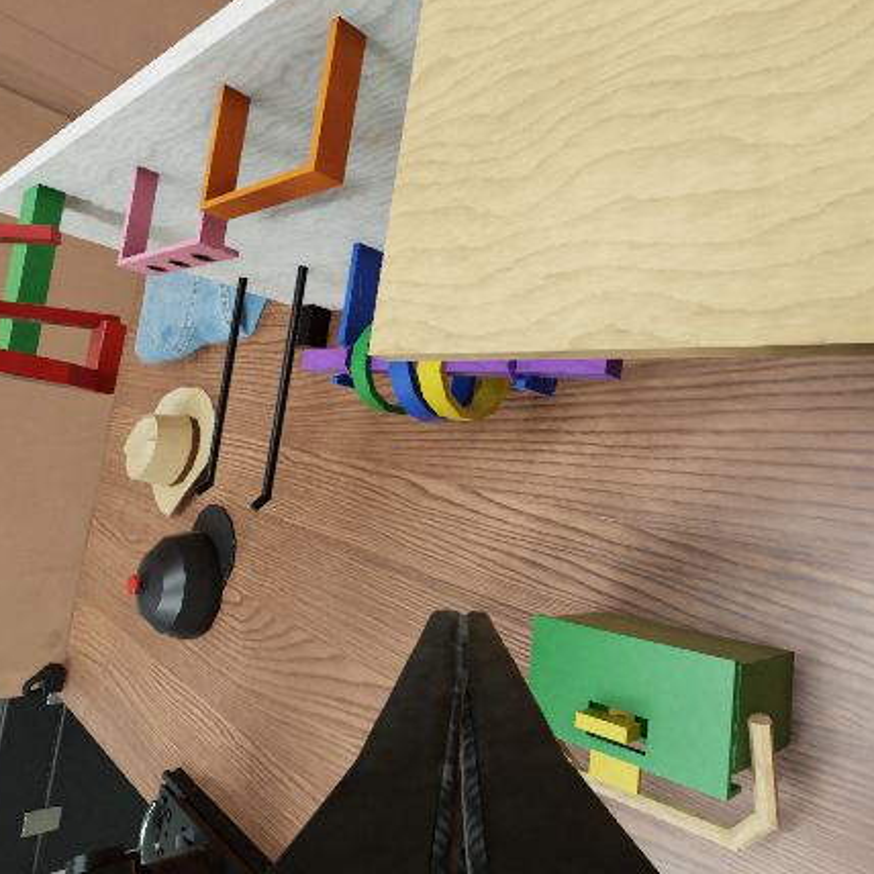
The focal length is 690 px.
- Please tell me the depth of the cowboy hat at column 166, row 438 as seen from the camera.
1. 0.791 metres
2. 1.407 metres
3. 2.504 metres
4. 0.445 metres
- 1.
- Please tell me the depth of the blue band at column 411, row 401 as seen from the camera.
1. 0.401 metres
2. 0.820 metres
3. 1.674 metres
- 1.
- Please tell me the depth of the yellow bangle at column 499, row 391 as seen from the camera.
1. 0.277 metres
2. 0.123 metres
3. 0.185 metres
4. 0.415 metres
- 4.
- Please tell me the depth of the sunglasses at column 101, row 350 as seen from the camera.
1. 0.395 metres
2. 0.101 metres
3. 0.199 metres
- 3.
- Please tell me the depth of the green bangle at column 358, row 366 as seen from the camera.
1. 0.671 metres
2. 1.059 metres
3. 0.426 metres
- 3.
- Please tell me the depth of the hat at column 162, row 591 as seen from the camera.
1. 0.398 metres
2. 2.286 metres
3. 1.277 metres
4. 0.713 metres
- 4.
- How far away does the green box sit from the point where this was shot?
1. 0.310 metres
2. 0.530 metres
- 1.
